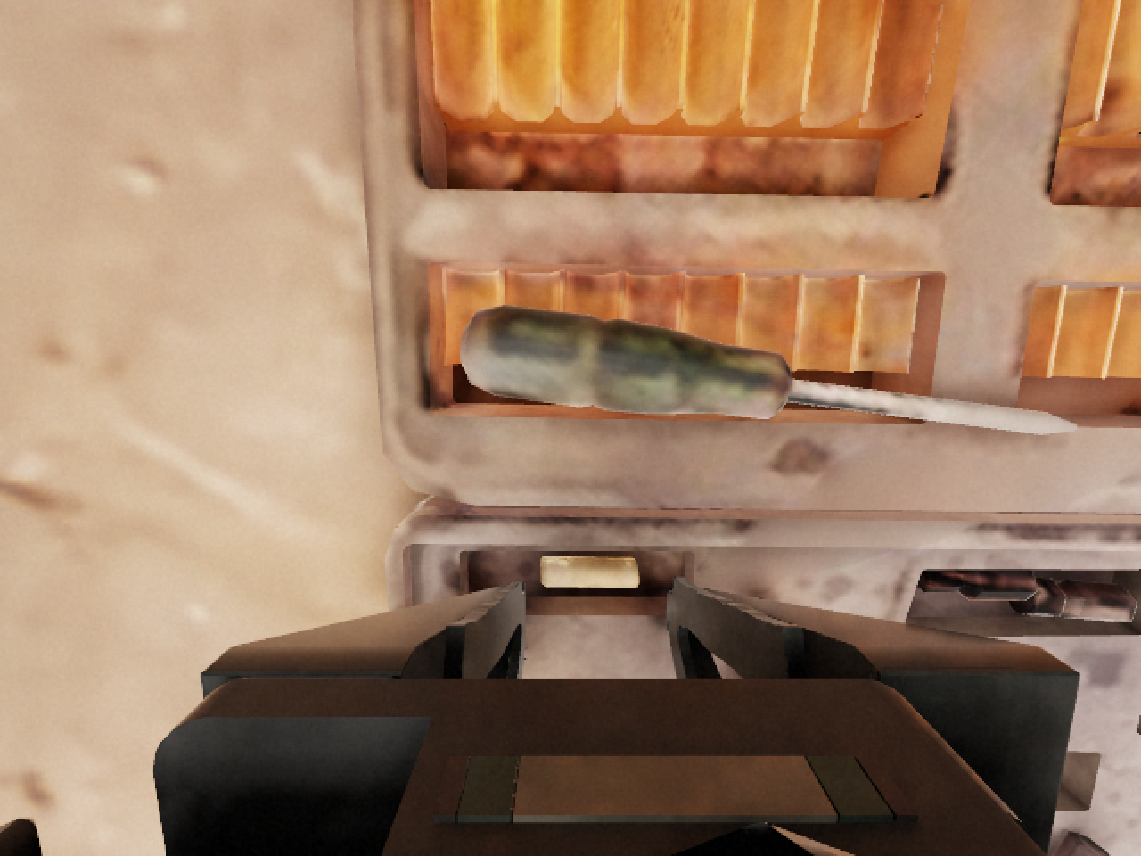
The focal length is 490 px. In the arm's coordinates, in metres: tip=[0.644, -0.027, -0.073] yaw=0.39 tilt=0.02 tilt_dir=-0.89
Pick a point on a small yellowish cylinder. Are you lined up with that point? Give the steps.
Small yellowish cylinder: pixel (607, 571)
Spot straight below the gripper: (594, 586)
Error right in the picture ≈ 0.004 m
Error up in the picture ≈ 0.005 m
Picture right, in the arm's axes = (cos(yaw), sin(yaw)) = (cos(0.39), sin(0.39)) = (0.925, 0.380)
Picture up, in the arm's axes = (-sin(yaw), cos(yaw)) = (-0.380, 0.925)
Move = error right × picture right + error up × picture up = 0.004 × (0.925, 0.380) + 0.005 × (-0.380, 0.925) = (0.002, 0.006) m
Target = tip + move = (0.644, -0.027) + (0.002, 0.006) = (0.646, -0.021) m
Length of the move = √(0.002² + 0.006²) = 0.006 m
Lined up (within 0.02 m)? 0.006 < 0.02, so yes
